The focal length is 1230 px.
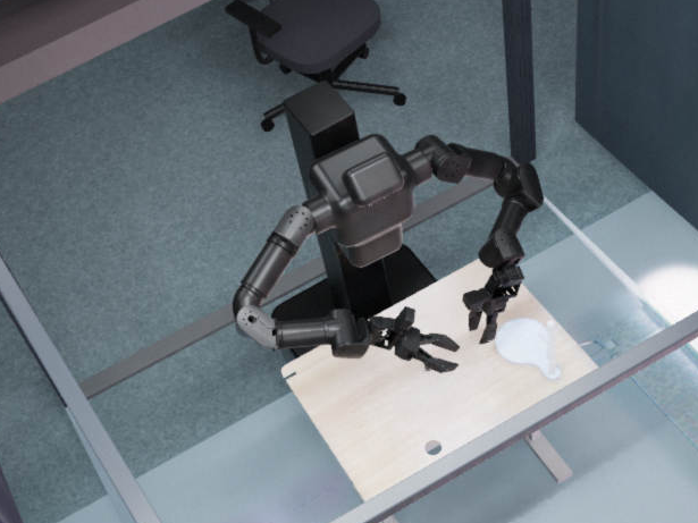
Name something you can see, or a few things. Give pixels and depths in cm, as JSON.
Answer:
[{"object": "white stand", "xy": [536, 346], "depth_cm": 374.7}]

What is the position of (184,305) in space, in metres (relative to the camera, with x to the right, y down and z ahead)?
(-0.649, 0.175, 4.847)

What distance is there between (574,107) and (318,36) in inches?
44.88

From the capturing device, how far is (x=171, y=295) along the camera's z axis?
4889 mm

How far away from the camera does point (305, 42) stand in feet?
16.388

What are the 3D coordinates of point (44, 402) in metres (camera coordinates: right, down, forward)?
(-1.150, 0.532, 4.652)

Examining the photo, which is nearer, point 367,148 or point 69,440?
point 367,148

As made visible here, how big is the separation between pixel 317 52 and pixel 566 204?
1.175 meters

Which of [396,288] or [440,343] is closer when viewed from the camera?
[440,343]

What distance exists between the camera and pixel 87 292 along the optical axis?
4.962 m

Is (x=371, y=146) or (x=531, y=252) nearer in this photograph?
(x=371, y=146)

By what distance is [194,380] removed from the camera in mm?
4616

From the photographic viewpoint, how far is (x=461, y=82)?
5414 mm

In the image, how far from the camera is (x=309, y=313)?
14.252 feet

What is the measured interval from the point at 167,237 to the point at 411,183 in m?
1.870

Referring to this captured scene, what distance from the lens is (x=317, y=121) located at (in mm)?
3486

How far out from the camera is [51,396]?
4.664m

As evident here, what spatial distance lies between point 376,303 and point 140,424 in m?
1.048
